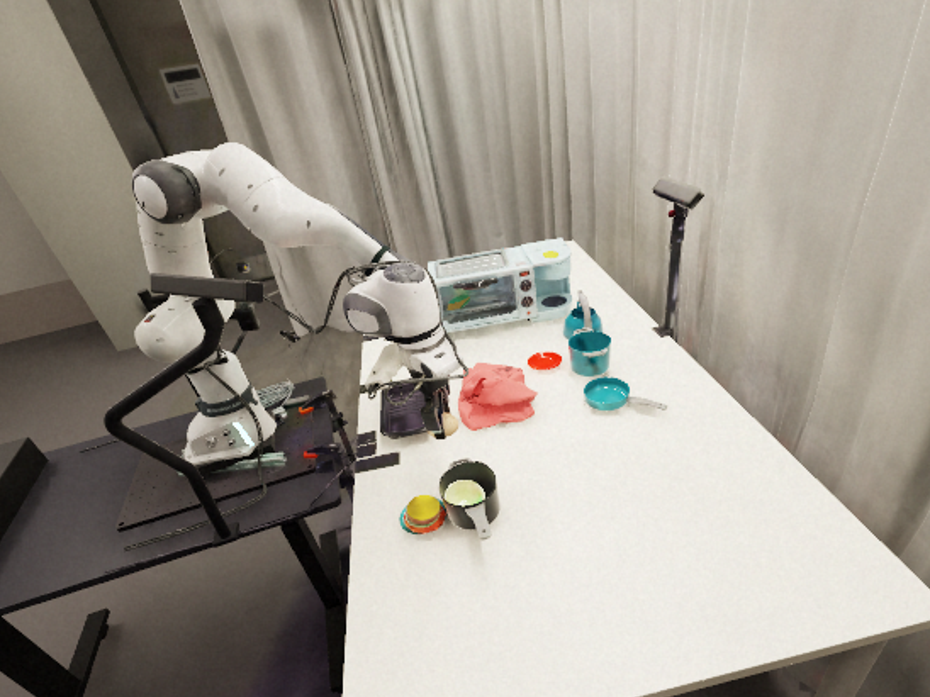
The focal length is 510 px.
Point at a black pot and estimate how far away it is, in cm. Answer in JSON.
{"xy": [465, 467], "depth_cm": 104.6}
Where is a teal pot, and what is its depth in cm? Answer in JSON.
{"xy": [582, 360], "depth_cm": 134.8}
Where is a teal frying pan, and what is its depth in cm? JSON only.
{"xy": [606, 390], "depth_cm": 131.5}
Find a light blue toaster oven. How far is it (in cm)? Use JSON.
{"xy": [516, 290], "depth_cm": 158.1}
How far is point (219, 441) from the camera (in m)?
1.252
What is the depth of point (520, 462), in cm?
114.7
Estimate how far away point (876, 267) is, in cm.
86.5
